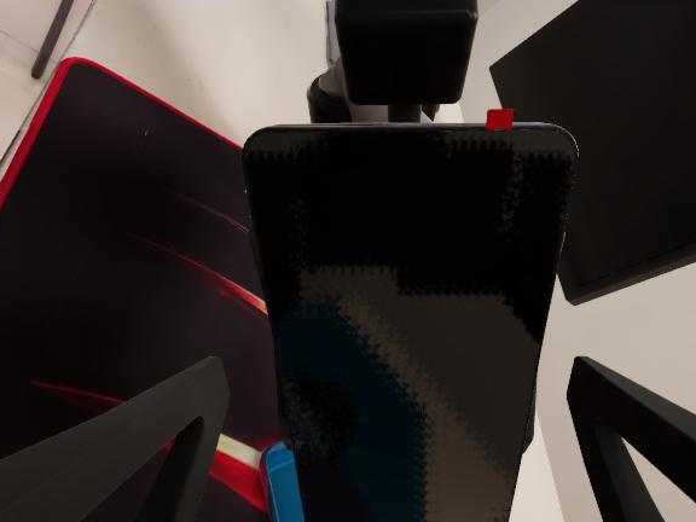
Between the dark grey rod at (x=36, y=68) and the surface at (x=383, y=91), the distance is 128 cm.
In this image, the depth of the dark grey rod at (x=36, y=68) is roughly 111 cm.
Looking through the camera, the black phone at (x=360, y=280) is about 11 cm away.
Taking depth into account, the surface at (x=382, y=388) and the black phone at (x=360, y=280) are 4 cm apart.
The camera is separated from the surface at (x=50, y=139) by 27 cm.
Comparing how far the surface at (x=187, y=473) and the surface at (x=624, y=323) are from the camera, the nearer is the surface at (x=187, y=473).
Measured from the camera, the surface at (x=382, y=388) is 13 cm away.
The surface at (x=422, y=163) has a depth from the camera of 9 cm.
